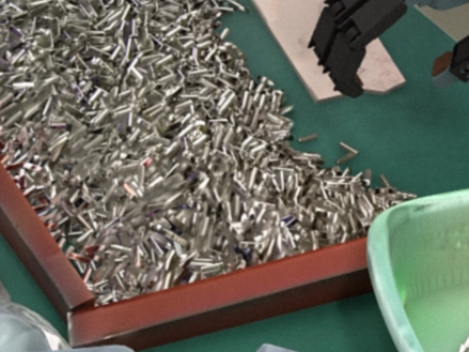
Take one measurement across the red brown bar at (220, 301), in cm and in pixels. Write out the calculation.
Real size ≈ 4.0 cm
Endpoints: (214, 276), (227, 328)
Size in pixels = √((227 - 214)² + (328 - 276)²) = 54 px
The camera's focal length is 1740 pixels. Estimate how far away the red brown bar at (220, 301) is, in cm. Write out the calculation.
Depth = focal length · real size / size in pixels = 1740 · 4.0 / 54 = 128.9 cm
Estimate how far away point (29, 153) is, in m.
1.355
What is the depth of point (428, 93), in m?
1.483
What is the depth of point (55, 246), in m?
1.299
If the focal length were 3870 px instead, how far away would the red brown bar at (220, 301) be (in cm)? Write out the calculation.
Depth = focal length · real size / size in pixels = 3870 · 4.0 / 54 = 286.7 cm
